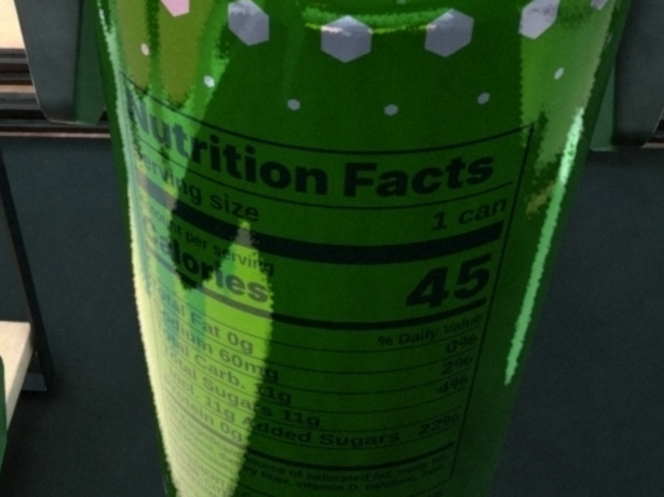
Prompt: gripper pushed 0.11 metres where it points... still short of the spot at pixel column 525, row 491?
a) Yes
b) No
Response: a) Yes

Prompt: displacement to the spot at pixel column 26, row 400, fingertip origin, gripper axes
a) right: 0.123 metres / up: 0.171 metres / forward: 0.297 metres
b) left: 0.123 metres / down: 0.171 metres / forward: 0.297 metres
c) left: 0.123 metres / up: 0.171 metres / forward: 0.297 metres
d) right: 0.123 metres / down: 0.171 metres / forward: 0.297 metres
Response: b) left: 0.123 metres / down: 0.171 metres / forward: 0.297 metres

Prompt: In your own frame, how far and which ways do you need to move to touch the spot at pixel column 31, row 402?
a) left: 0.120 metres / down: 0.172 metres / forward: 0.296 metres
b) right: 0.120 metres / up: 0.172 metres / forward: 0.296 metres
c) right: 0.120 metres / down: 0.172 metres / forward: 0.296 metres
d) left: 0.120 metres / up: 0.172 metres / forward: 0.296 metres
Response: a) left: 0.120 metres / down: 0.172 metres / forward: 0.296 metres

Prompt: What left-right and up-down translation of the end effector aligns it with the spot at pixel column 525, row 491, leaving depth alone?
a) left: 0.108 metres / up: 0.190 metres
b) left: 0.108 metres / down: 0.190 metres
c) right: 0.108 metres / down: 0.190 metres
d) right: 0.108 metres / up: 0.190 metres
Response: c) right: 0.108 metres / down: 0.190 metres

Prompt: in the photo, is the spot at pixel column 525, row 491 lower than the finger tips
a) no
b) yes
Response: b) yes

